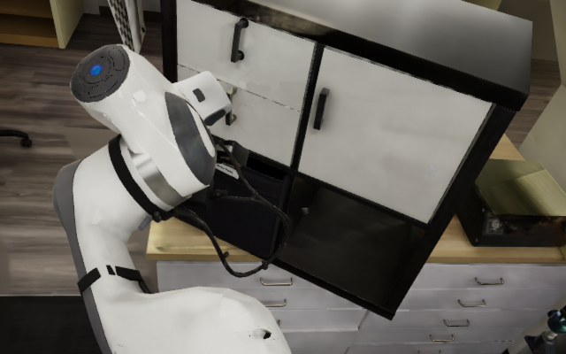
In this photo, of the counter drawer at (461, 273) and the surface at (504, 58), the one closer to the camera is the surface at (504, 58).
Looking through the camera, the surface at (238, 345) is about 0.30 m away.
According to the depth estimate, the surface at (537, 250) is 1.58 m from the camera.
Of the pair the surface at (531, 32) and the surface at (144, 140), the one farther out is the surface at (531, 32).
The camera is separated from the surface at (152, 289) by 2.19 m.
